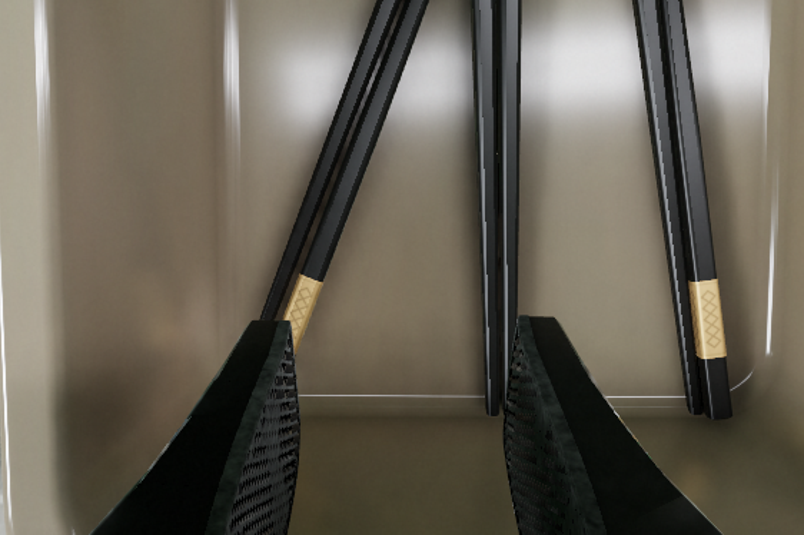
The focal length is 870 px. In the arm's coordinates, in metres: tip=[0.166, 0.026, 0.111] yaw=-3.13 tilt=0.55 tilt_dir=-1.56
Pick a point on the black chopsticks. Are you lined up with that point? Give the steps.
Black chopsticks: at (487, 218)
Spot straight below the gripper: (400, 272)
Error right in the picture ~ 0.025 m
Error up in the picture ~ 0.017 m
Picture right, in the arm's axes = (cos(yaw), sin(yaw)) = (cos(-3.13), sin(-3.13)) = (-1.000, -0.012)
Picture up, in the arm's axes = (-sin(yaw), cos(yaw)) = (0.012, -1.000)
Move = error right * picture right + error up * picture up = 0.025 * (-1.000, -0.012) + 0.017 * (0.012, -1.000) = (-0.025, -0.017) m
New position = tip + move = (0.166, 0.026) + (-0.025, -0.017) = (0.141, 0.009) m
Distance to move = sqrt((-0.025)**2 + (-0.017)**2) = 0.030 m
Lined up (within 0.02 m)? 0.030 >= 0.02, so no
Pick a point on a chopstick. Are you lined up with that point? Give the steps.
Chopstick: at (364, 132)
Spot straight below the gripper: (400, 272)
Error right in the picture ~ -0.012 m
Error up in the picture ~ 0.042 m
Picture right, in the arm's axes = (cos(yaw), sin(yaw)) = (cos(-3.13), sin(-3.13)) = (-1.000, -0.012)
Picture up, in the arm's axes = (-sin(yaw), cos(yaw)) = (0.012, -1.000)
Move = error right * picture right + error up * picture up = -0.012 * (-1.000, -0.012) + 0.042 * (0.012, -1.000) = (0.013, -0.042) m
New position = tip + move = (0.166, 0.026) + (0.013, -0.042) = (0.179, -0.016) m
Distance to move = sqrt(0.013**2 + (-0.042)**2) = 0.044 m
Lined up (within 0.02 m)? 0.044 >= 0.02, so no
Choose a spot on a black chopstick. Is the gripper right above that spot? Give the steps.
Black chopstick: at (273, 301)
Spot straight below the gripper: (400, 272)
Error right in the picture ~ -0.038 m
Error up in the picture ~ -0.008 m
Picture right, in the arm's axes = (cos(yaw), sin(yaw)) = (cos(-3.13), sin(-3.13)) = (-1.000, -0.012)
Picture up, in the arm's axes = (-sin(yaw), cos(yaw)) = (0.012, -1.000)
Move = error right * picture right + error up * picture up = -0.038 * (-1.000, -0.012) + (-0.008) * (0.012, -1.000) = (0.038, 0.008) m
New position = tip + move = (0.166, 0.026) + (0.038, 0.008) = (0.204, 0.034) m
Distance to move = sqrt(0.038**2 + 0.008**2) = 0.039 m
Lined up (within 0.02 m)? 0.039 >= 0.02, so no
